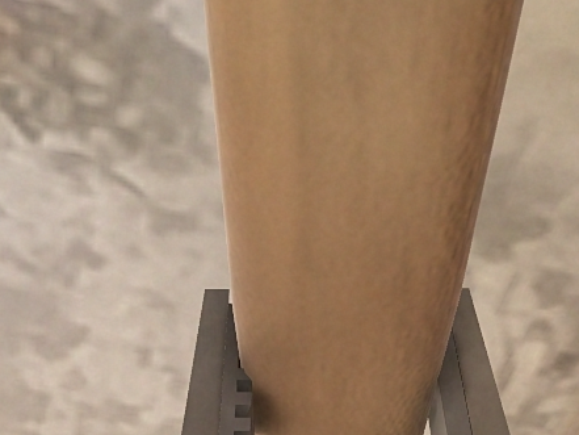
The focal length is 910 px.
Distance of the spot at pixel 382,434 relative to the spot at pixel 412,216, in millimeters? 39
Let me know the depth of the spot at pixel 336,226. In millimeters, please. 96
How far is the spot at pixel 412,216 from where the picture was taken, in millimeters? 96
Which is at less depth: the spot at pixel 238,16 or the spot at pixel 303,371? spot at pixel 238,16
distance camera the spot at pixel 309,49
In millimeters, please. 82
